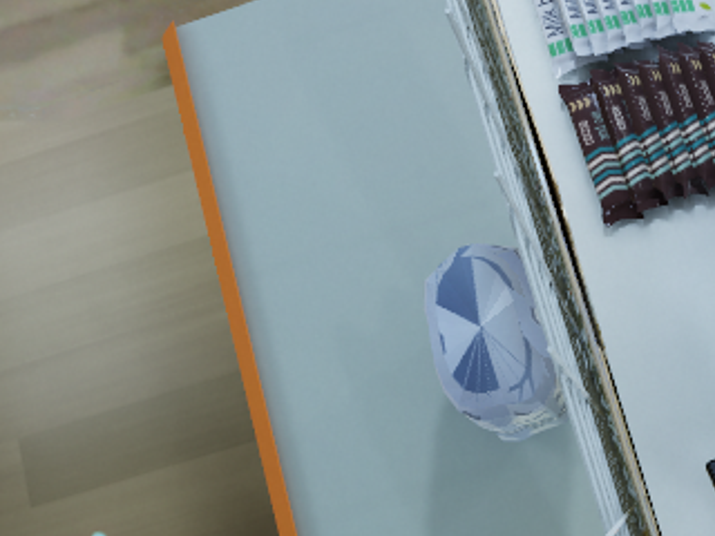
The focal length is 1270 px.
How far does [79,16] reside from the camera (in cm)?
241.6

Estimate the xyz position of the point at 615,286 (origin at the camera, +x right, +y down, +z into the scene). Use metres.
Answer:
(0.245, 0.018, 1.197)

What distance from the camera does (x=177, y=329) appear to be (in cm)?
227.0

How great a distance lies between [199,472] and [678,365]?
1217mm

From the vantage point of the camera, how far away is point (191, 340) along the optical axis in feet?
7.417

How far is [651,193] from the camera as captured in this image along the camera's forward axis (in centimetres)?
118.7

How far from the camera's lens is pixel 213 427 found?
7.303ft

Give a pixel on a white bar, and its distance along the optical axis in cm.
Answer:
(642, 10), 120.2 cm

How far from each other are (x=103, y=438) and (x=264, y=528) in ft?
1.085

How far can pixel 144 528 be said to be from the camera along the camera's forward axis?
222.5 centimetres

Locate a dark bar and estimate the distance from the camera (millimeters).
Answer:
[673, 141], 1175 millimeters

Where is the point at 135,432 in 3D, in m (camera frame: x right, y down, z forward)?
(-0.384, 0.284, 2.256)

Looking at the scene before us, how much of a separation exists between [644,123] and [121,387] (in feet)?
4.369

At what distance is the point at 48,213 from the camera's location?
2363 millimetres

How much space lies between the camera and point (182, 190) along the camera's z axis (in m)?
2.311

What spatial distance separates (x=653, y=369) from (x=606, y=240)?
130mm
